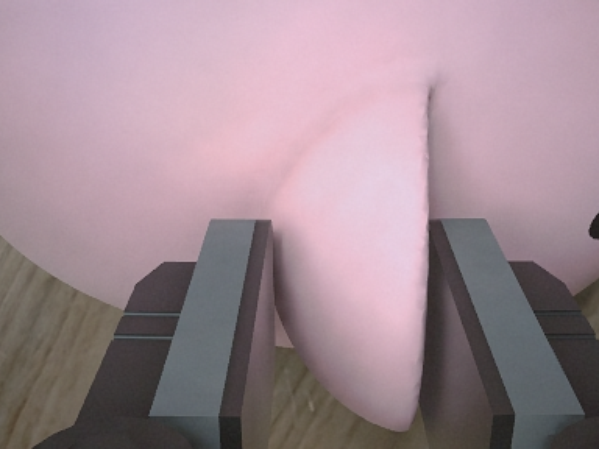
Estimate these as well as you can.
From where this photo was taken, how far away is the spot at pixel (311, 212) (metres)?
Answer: 0.086 m
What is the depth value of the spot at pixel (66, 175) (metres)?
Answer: 0.106 m
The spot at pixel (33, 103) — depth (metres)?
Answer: 0.103 m
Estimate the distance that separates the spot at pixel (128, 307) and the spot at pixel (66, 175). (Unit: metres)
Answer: 0.035 m
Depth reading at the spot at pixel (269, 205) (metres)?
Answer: 0.096 m
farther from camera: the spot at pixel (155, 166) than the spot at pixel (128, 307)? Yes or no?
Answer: yes
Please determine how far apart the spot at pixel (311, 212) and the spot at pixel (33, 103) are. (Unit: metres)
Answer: 0.042 m
